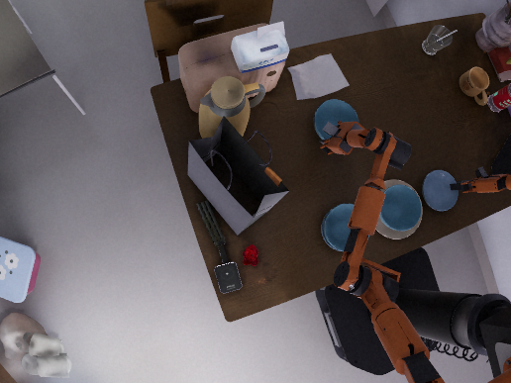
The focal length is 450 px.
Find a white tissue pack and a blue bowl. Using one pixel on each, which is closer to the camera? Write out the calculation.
White tissue pack: at (247, 50), depth: about 108.9 cm
Blue bowl: at (404, 209), depth: about 138.5 cm
Compare the depths: 108.9 < 138.5
Answer: white tissue pack
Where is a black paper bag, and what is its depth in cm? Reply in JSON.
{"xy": [243, 162], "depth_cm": 118.5}
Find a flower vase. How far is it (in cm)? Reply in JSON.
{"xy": [507, 17], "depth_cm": 129.9}
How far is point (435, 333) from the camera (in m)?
1.196
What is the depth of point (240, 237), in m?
1.301
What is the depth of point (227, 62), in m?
1.144
